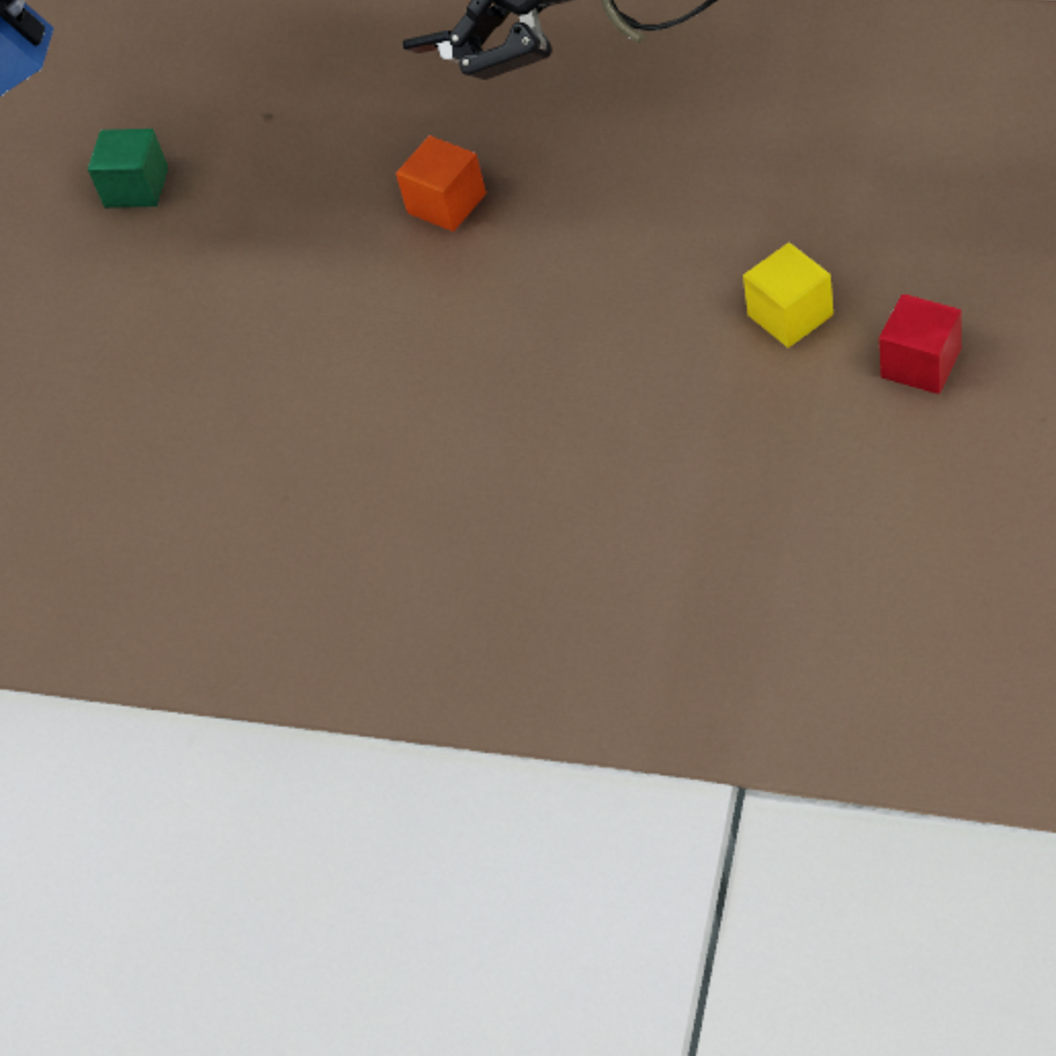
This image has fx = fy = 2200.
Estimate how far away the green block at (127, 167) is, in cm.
188.6
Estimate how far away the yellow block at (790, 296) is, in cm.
173.4
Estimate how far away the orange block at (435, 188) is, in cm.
193.8
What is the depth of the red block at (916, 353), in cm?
166.9
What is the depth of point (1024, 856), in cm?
144.5
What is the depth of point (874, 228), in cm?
178.6
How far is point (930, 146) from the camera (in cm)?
183.4
